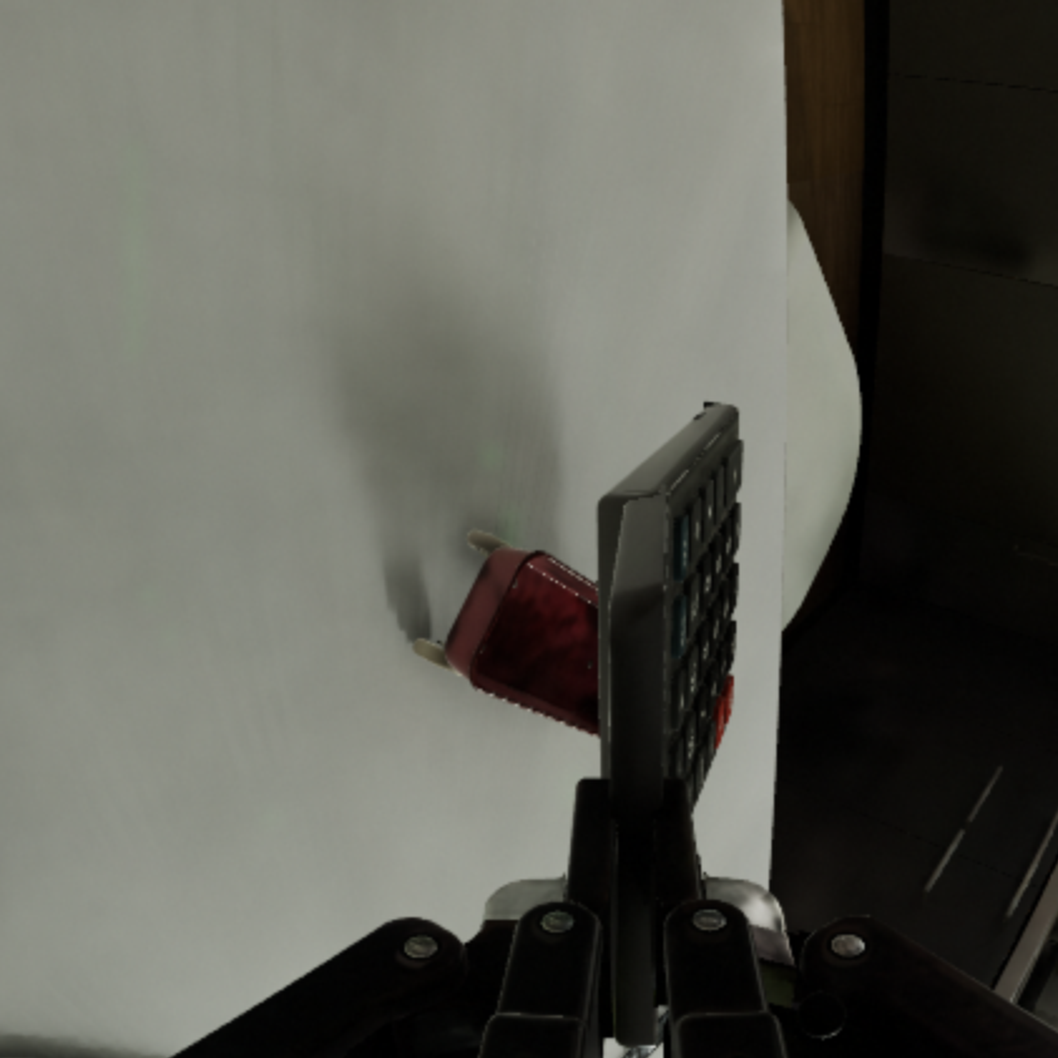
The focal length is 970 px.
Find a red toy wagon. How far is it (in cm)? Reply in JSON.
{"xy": [544, 647], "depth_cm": 35.0}
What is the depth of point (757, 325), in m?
0.459
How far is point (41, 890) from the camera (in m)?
0.232
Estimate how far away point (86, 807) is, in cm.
24.0
